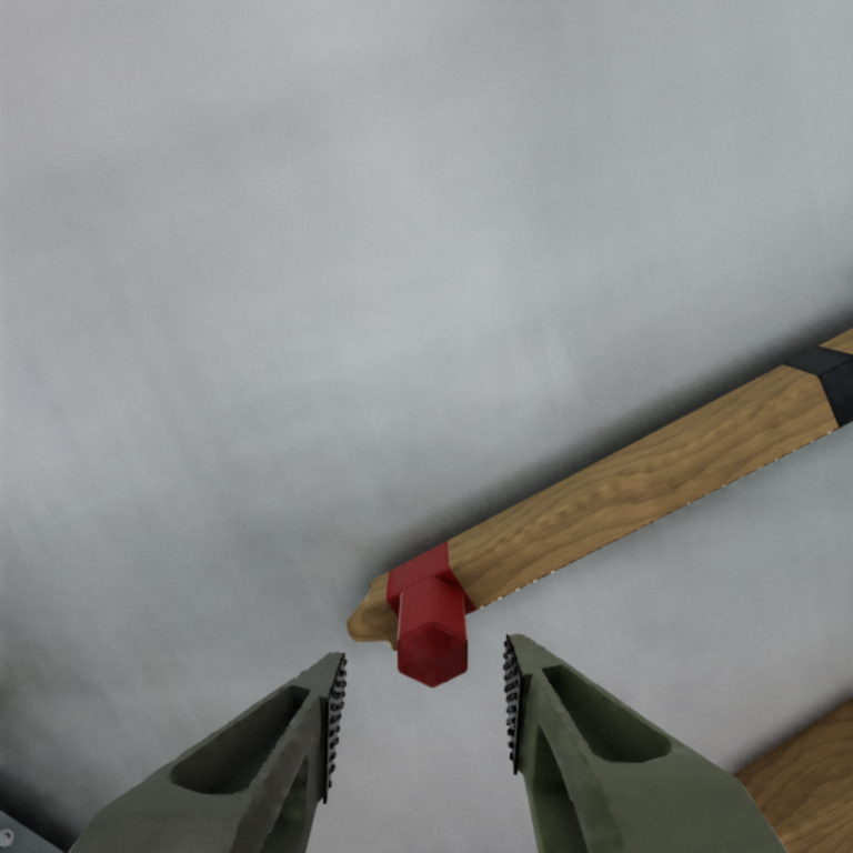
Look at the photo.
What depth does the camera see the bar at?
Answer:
157 mm.
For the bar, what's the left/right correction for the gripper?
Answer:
Right: 54 mm.
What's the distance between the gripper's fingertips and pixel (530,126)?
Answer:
136 mm.
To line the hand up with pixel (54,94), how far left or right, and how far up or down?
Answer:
Left: 93 mm, up: 131 mm.
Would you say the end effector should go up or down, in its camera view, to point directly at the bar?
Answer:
Up.
